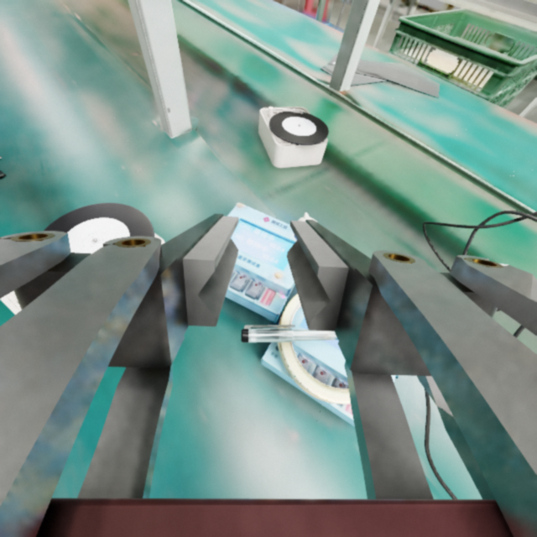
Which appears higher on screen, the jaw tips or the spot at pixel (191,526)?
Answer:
The jaw tips.
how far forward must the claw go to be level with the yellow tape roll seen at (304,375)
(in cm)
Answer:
1.2 centimetres.
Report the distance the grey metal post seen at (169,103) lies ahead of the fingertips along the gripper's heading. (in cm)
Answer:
32.0 centimetres.
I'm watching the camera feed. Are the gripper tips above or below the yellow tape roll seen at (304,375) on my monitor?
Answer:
Above.
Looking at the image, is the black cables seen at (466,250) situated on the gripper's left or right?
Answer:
Right.
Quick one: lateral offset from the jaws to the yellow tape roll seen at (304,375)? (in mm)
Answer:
Right: 29 millimetres.
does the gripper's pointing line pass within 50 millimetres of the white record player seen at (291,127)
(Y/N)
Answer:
N.
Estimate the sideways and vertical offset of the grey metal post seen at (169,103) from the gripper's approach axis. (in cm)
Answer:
Left: 14.4 centimetres / up: 13.2 centimetres.
